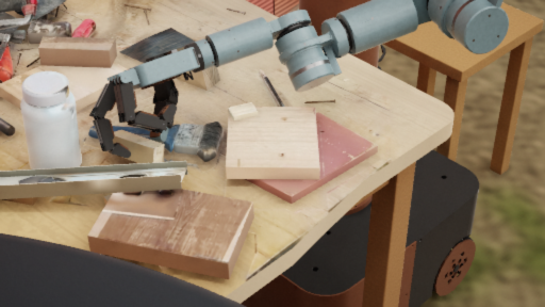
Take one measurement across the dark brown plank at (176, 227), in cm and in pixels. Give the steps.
Actual size ~ 19.5 cm
Edges: (101, 212), (244, 241)
Size in pixels = sqrt((244 - 101)**2 + (241 - 212)**2) = 146 px
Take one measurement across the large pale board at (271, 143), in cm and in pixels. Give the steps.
Actual size ~ 13.2 cm
Edges: (226, 143), (318, 143)
Size in pixels = 318 - 226 = 92 px
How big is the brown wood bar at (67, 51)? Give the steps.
Actual size ~ 12.3 cm
Edges: (39, 50), (116, 53)
Size in pixels = sqrt((116 - 39)**2 + (53 - 50)**2) = 77 px
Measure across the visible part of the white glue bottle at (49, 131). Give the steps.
Actual size ~ 7.2 cm
Edges: (25, 135), (77, 128)
Size in pixels = sqrt((77 - 25)**2 + (135 - 128)**2) = 52 px
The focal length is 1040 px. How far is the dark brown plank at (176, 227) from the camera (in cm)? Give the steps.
Distance = focal length * actual size / size in pixels = 1040 * 19.5 / 146 = 138.9 cm
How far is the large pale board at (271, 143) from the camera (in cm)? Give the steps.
Distance = focal length * actual size / size in pixels = 1040 * 13.2 / 92 = 149.2 cm
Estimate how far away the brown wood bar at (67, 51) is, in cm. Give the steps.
Distance = focal length * actual size / size in pixels = 1040 * 12.3 / 77 = 166.1 cm
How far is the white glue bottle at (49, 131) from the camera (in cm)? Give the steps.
Distance = focal length * actual size / size in pixels = 1040 * 7.2 / 52 = 144.0 cm
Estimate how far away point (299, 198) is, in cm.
146.4
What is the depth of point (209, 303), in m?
0.684
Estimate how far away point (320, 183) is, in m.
1.485
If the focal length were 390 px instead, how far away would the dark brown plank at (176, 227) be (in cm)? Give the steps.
Distance = focal length * actual size / size in pixels = 390 * 19.5 / 146 = 52.1 cm
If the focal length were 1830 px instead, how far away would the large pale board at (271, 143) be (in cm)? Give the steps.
Distance = focal length * actual size / size in pixels = 1830 * 13.2 / 92 = 262.6 cm
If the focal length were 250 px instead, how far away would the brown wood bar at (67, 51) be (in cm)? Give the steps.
Distance = focal length * actual size / size in pixels = 250 * 12.3 / 77 = 39.9 cm
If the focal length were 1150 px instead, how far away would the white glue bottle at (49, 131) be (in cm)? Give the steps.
Distance = focal length * actual size / size in pixels = 1150 * 7.2 / 52 = 159.2 cm
